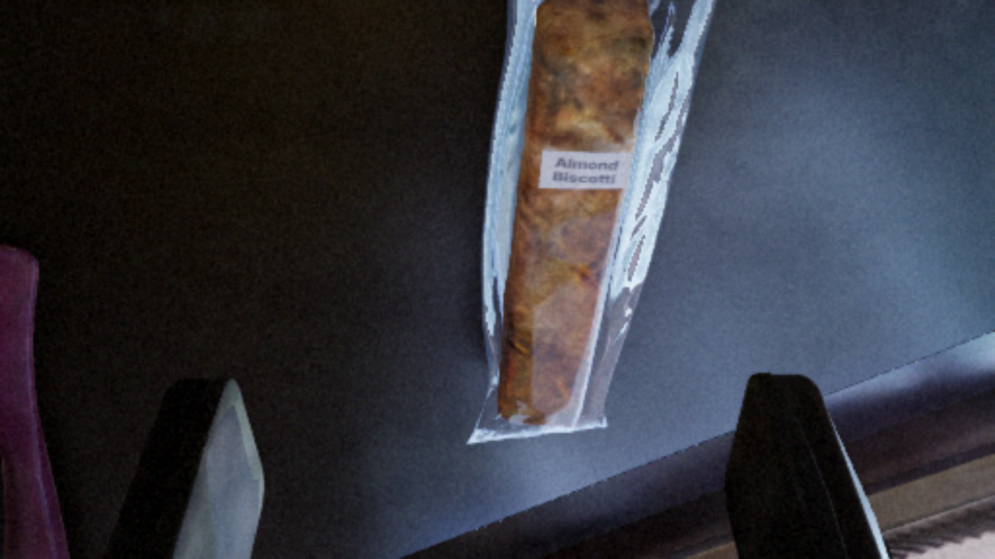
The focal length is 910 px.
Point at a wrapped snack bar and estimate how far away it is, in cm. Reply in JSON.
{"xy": [587, 154], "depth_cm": 19.9}
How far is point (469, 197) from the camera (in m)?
0.234
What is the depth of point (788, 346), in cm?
27.5
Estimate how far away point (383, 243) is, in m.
0.243
